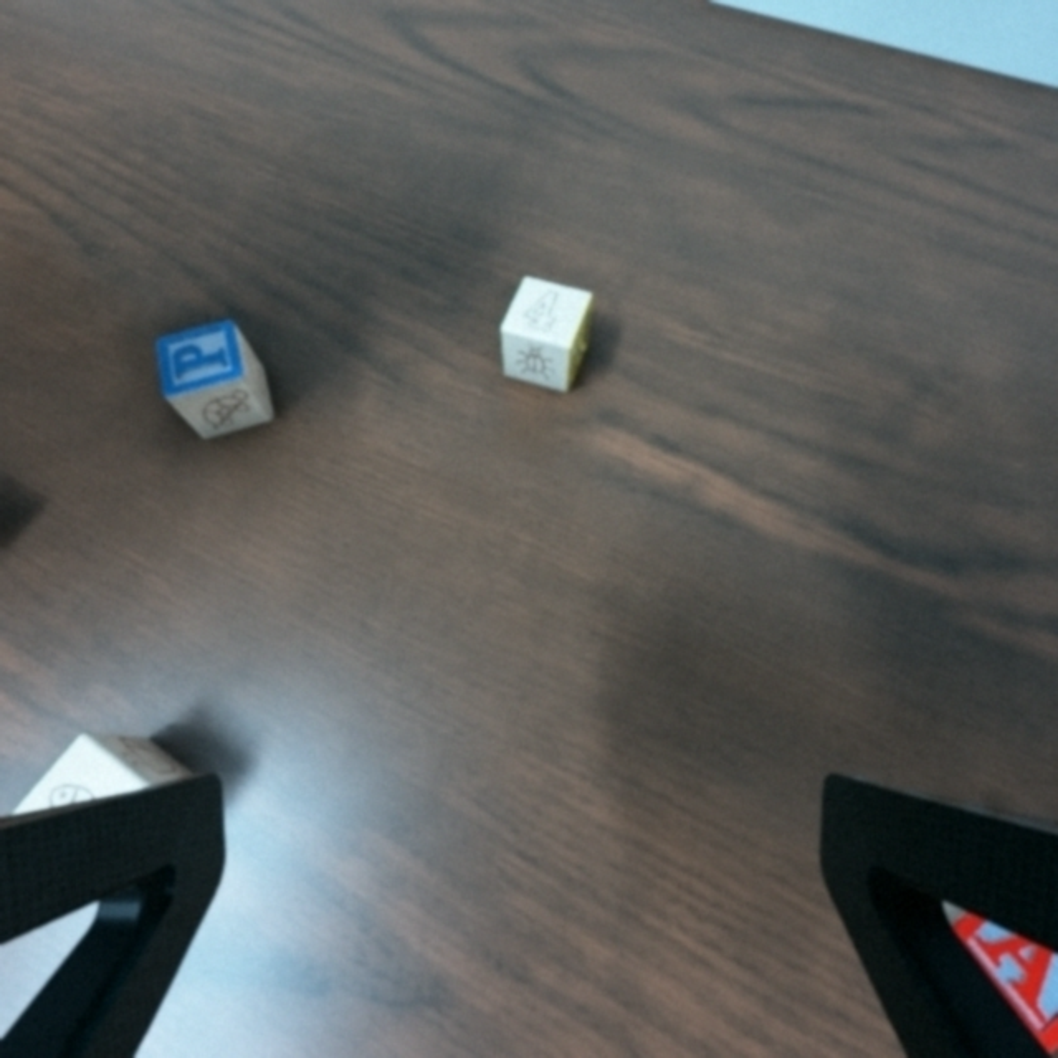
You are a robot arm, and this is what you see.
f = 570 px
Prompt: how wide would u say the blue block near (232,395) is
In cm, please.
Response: 4 cm

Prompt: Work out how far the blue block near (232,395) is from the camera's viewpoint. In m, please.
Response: 0.23 m

